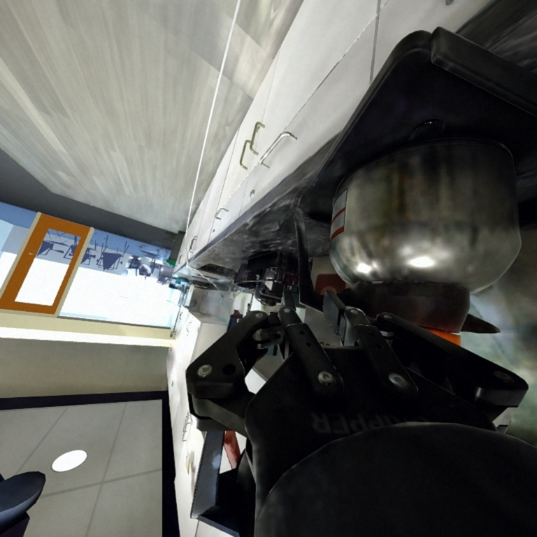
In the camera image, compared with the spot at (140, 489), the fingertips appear higher.
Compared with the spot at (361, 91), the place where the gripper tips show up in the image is lower.
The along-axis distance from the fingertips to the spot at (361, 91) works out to 5 inches.
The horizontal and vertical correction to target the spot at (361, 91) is 3 inches to the right and 9 inches up.
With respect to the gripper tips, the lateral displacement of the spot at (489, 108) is 5 inches to the right.
